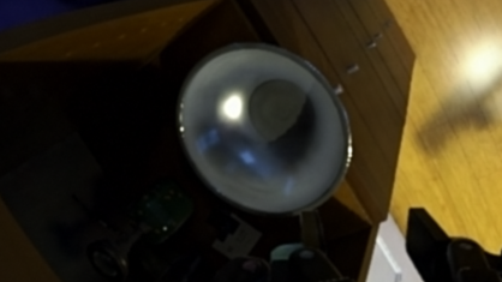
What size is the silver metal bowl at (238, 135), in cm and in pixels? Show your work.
Actual size ≈ 19.5 cm
Opposite edges: (197, 63), (330, 196)
Apparent size = √((330 − 197)² + (196 − 63)²) = 188 px
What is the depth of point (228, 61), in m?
0.419
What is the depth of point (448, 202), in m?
1.670
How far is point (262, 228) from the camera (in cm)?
56.1
